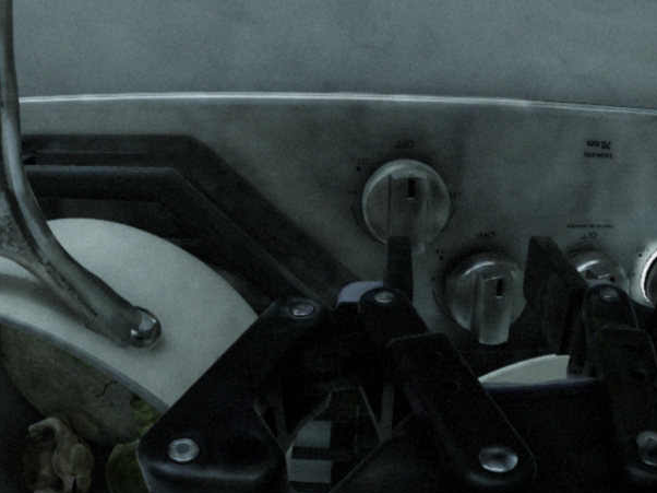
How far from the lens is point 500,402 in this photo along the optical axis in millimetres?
93

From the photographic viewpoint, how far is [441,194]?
256mm

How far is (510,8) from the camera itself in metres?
0.246

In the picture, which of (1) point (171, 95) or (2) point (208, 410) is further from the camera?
(1) point (171, 95)

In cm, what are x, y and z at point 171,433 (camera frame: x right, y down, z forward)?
(-2.6, 3.2, 8.4)

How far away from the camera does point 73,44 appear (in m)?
0.269

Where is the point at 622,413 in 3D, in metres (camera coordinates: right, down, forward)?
(0.048, 0.029, 0.077)

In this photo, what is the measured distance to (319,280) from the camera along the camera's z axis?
1.115ft

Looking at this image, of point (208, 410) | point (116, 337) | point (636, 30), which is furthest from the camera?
point (636, 30)

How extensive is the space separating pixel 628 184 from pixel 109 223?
10.80 inches

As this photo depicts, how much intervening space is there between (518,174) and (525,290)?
12.5 centimetres

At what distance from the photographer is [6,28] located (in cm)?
11.9

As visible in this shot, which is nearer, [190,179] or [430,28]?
[430,28]

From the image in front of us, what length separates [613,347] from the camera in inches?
3.72

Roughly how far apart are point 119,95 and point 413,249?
0.589 ft

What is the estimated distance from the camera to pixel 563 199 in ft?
0.910

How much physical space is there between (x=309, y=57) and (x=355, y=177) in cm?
6.8

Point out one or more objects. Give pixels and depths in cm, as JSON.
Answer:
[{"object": "mushroom", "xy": [45, 459], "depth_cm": 26.9}, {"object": "flat round food", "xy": [27, 377], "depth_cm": 29.2}]
